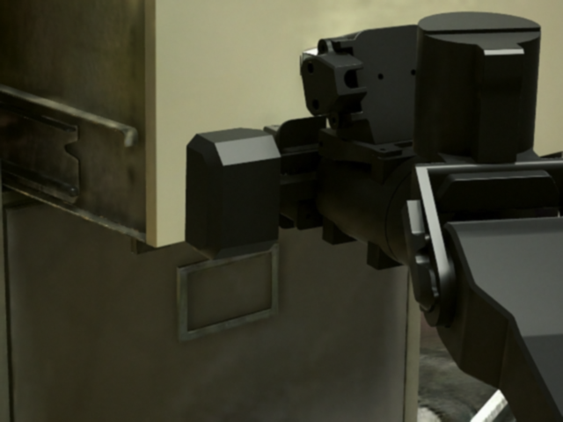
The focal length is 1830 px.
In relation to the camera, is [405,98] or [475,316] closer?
[475,316]

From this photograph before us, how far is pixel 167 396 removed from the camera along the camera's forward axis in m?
1.24

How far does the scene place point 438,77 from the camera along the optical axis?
2.727 feet

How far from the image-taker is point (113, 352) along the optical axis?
1.20 m

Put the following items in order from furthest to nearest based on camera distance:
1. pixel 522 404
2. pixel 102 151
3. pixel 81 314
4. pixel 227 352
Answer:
pixel 227 352
pixel 81 314
pixel 102 151
pixel 522 404

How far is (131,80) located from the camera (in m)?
1.01

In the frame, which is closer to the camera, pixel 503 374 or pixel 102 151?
pixel 503 374

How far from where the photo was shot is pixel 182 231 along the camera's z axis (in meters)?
1.01

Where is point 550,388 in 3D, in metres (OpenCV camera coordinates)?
(0.106, 0.070, 0.719)

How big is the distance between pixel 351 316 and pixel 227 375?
0.388 ft

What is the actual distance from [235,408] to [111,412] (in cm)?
10.9

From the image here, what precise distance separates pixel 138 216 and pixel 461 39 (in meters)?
0.27

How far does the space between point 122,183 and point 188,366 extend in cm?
24.9

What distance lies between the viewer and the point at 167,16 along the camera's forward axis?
97.2cm

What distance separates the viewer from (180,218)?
1.01 metres

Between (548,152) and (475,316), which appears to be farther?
(548,152)

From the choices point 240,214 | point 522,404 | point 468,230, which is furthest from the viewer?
point 240,214

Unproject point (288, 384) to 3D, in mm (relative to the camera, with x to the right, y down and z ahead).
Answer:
(5, 125, 1317)

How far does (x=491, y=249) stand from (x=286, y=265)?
508 millimetres

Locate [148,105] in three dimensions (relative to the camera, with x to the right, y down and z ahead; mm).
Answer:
(-72, -57, 986)

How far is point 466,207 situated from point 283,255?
46.7 cm

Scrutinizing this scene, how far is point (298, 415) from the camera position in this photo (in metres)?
1.33

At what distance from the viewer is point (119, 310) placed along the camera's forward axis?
119.7 cm
